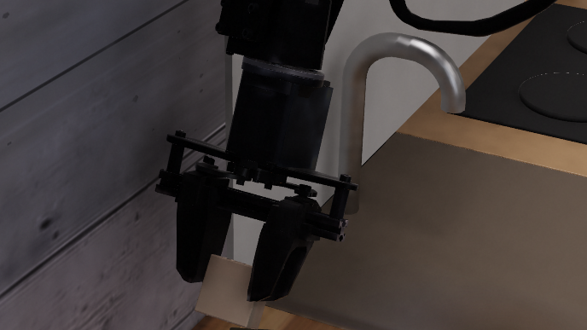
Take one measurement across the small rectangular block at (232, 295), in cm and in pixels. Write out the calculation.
Real size ≈ 2.9 cm
Opposite edges: (225, 321), (243, 262)
Apparent size = sqrt((243 - 225)^2 + (321 - 262)^2) = 62 px
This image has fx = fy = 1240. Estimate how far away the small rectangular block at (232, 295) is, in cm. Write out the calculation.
Distance = focal length * real size / apparent size = 1240 * 2.9 / 62 = 58.0 cm
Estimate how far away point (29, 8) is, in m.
0.529
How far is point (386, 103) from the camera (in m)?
0.946
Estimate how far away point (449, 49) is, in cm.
105.0
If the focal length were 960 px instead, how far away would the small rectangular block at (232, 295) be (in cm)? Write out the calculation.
Distance = focal length * real size / apparent size = 960 * 2.9 / 62 = 44.9 cm
